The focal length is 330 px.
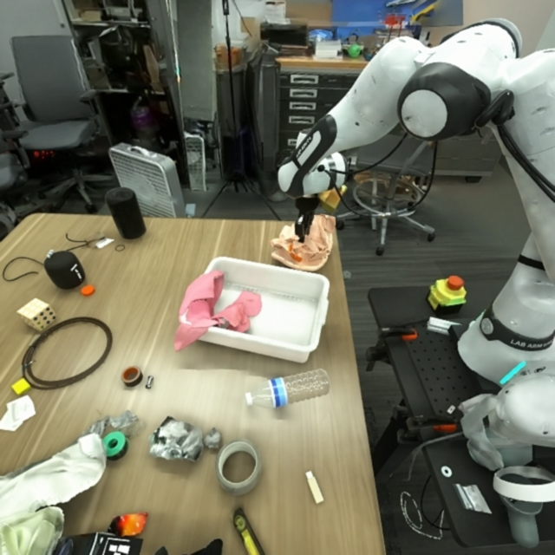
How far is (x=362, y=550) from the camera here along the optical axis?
593 mm

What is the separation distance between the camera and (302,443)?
720 millimetres

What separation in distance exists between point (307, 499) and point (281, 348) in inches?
12.41

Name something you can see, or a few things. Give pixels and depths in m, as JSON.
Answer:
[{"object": "pink cloth", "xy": [239, 323], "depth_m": 0.892}, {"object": "black tall speaker", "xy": [127, 228], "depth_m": 1.170}, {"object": "dark flat bar", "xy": [250, 545], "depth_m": 0.584}, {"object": "chair", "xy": [75, 140], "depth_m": 2.213}, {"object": "peach cloth", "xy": [320, 226], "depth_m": 1.109}]

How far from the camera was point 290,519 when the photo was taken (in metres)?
0.624

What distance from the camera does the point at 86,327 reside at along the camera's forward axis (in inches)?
36.67

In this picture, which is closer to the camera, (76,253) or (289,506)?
(289,506)

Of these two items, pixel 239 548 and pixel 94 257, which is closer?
pixel 239 548

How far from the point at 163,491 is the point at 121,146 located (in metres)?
2.206

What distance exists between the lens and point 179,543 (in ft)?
1.956

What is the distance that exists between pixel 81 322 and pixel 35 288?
235 mm

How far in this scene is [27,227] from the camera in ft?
4.122

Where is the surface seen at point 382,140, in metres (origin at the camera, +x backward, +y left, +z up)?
(-2.238, -0.714, 0.926)

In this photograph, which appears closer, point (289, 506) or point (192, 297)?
point (289, 506)

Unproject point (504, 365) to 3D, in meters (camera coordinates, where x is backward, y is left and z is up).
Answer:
(-0.682, -0.468, -0.182)

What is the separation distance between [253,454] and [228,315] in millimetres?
341

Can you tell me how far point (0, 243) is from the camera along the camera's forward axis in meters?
1.188

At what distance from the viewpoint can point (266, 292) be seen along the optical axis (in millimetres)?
1032
